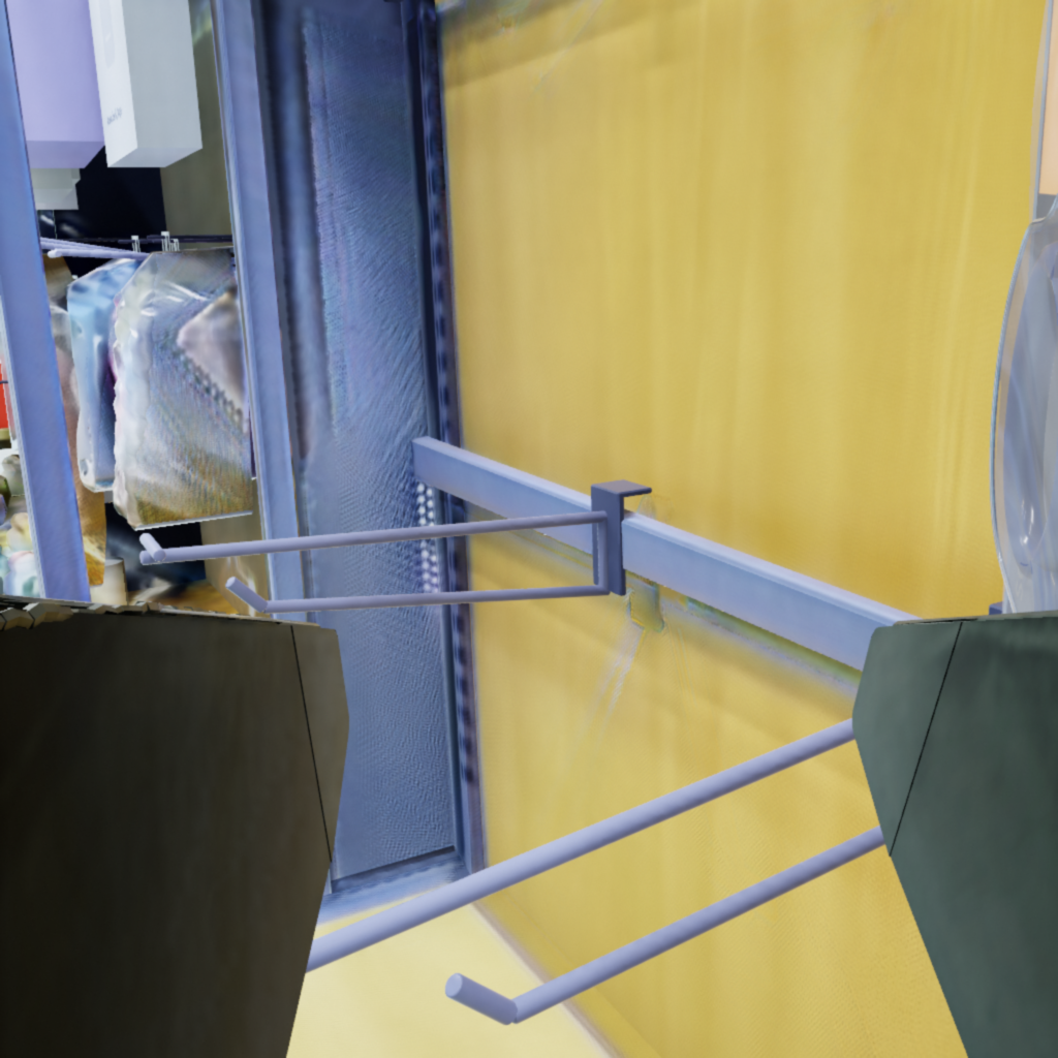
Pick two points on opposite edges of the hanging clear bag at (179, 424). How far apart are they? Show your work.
Physical size ≈ 20.4 cm
Edges: (172, 251), (184, 523)
Size in pixels = √((184 - 172)² + (523 - 251)²) = 272 px
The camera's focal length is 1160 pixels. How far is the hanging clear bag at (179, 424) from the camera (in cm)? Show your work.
Depth = focal length × physical size / size in pixels = 1160 × 20.4 / 272 = 87.0 cm
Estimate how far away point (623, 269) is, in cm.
62.0
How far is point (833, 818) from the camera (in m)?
0.531
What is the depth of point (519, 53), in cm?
68.6
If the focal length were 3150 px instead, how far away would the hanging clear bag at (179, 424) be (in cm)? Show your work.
Depth = focal length × physical size / size in pixels = 3150 × 20.4 / 272 = 236.2 cm
